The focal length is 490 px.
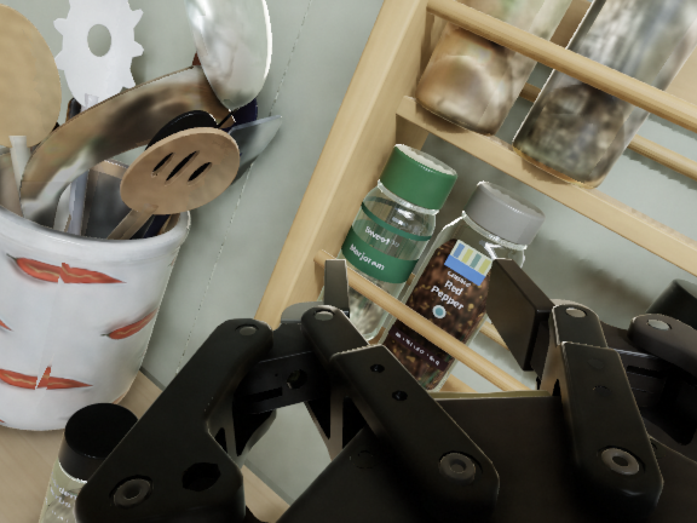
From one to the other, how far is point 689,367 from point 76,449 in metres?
0.28

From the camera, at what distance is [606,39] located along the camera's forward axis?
0.609ft

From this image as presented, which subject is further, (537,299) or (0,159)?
(0,159)

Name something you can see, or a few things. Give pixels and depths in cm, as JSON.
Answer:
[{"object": "slotted wooden spoon", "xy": [155, 195], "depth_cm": 28.9}, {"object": "ladle", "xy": [240, 55], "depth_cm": 26.0}]

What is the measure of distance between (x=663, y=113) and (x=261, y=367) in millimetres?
164

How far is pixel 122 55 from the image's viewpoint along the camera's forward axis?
1.164 feet

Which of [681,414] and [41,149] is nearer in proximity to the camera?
[681,414]

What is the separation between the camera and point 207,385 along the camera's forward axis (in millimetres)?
96

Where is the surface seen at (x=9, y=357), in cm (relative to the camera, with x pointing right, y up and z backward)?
(-22.6, -6.4, -32.5)

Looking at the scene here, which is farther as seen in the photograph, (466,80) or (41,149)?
(41,149)

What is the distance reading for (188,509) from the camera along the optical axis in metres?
0.07

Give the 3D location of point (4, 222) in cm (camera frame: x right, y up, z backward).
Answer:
(-19.9, 2.3, -28.2)

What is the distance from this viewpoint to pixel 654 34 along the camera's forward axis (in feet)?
0.59

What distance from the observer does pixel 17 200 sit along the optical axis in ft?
1.22

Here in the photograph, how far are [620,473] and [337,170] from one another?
17.5cm

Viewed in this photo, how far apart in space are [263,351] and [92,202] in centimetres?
36.6

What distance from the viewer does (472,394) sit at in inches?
3.95

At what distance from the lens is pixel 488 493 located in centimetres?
6.9
